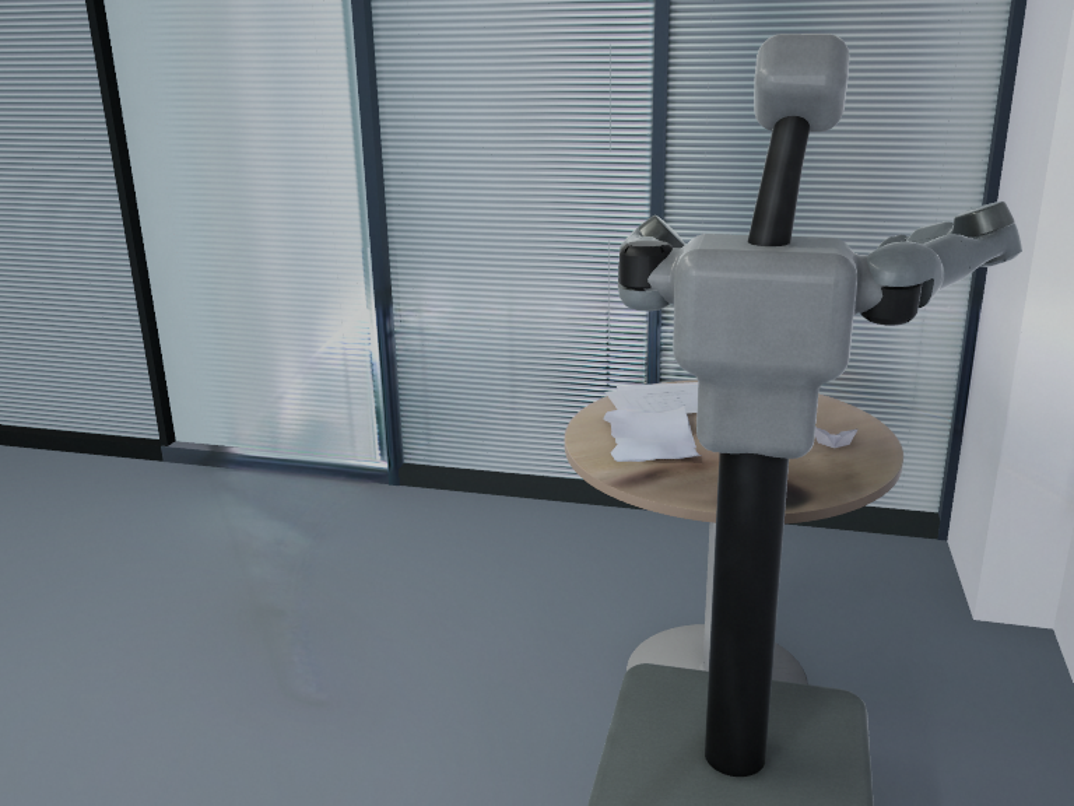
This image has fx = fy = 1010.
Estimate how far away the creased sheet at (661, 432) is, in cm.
257.1
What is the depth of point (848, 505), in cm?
223.0
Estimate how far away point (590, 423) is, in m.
2.67
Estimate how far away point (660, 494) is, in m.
2.28
